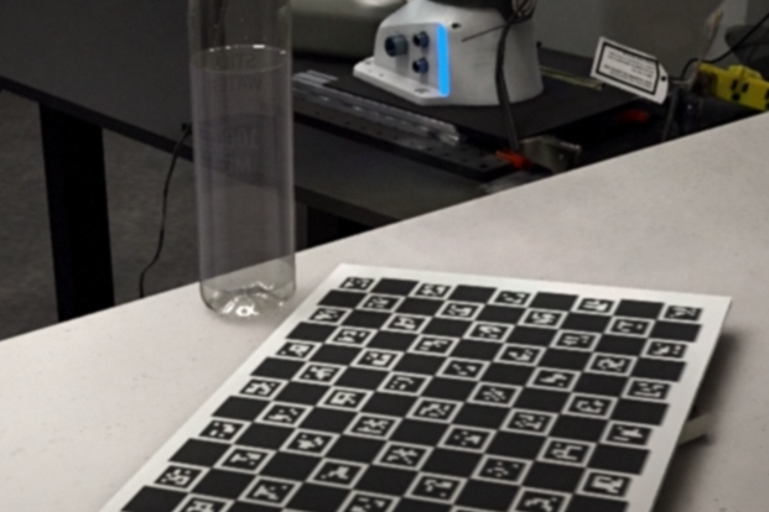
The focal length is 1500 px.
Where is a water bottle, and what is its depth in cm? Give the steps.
Pixel: (238, 114)
Endpoints: (192, 129), (293, 126)
Apparent size = √((293 - 192)² + (129 - 126)²) = 101 px
Actual size ≈ 7.1 cm
Depth = focal length × actual size / apparent size = 1500 × 7.1 / 101 = 105.4 cm
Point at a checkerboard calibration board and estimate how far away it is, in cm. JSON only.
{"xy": [321, 456], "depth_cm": 90.0}
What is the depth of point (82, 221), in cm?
247.6
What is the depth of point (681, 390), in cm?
93.5
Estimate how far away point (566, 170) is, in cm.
148.5
